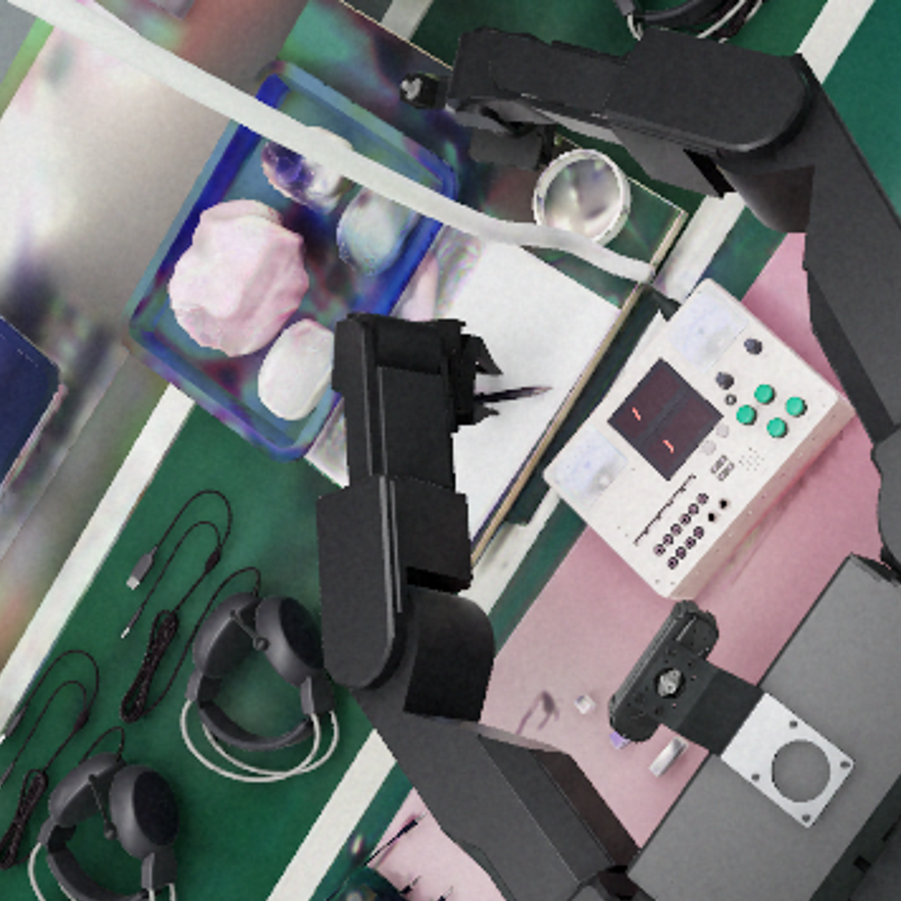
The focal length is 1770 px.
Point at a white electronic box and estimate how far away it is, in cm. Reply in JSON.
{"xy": [722, 454], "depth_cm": 160.3}
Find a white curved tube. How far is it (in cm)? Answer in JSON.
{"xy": [120, 41], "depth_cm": 104.7}
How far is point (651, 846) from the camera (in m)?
1.161
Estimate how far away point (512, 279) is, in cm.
170.0
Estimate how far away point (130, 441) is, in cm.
192.8
